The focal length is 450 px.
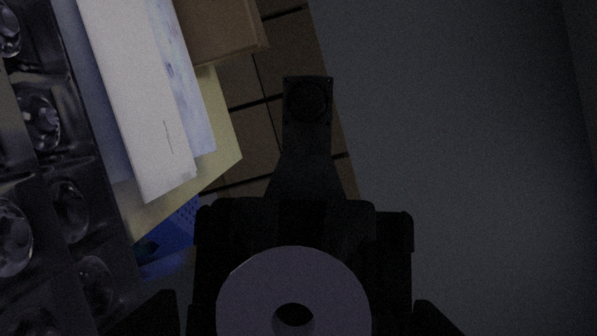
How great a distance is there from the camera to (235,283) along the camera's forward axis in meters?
0.11

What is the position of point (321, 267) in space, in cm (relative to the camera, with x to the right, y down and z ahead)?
(0.6, 2.5, 11.2)

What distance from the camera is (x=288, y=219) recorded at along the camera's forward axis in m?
0.20

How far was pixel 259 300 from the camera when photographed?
11.6 centimetres

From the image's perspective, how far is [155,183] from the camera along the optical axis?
384 mm

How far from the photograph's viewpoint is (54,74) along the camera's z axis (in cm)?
30.1

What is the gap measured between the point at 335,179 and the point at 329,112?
0.03 meters

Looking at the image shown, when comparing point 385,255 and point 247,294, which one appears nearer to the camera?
point 247,294

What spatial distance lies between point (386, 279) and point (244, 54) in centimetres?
77.3

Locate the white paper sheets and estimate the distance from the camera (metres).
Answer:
(131, 95), 0.385 metres

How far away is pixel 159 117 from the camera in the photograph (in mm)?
437

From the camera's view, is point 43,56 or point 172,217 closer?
point 43,56

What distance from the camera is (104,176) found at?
0.31 metres

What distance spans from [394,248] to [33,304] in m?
0.19

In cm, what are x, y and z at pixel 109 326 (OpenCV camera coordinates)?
(-12.1, 10.1, 28.9)

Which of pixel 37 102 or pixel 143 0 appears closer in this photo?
pixel 37 102

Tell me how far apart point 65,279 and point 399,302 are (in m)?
0.18

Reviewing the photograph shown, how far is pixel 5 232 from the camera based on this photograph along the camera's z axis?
0.21 m
